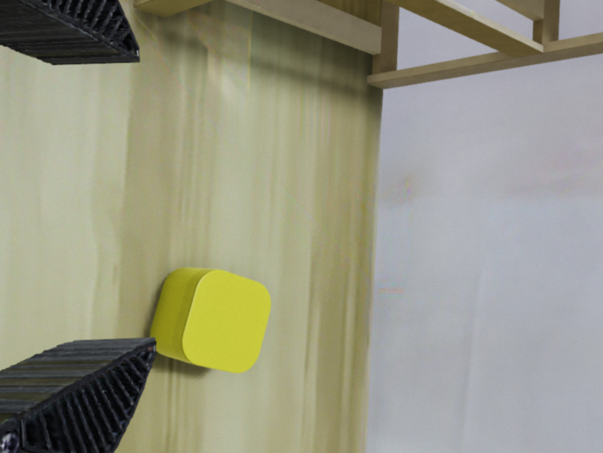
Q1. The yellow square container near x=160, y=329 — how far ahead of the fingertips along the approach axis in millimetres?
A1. 171 millimeters

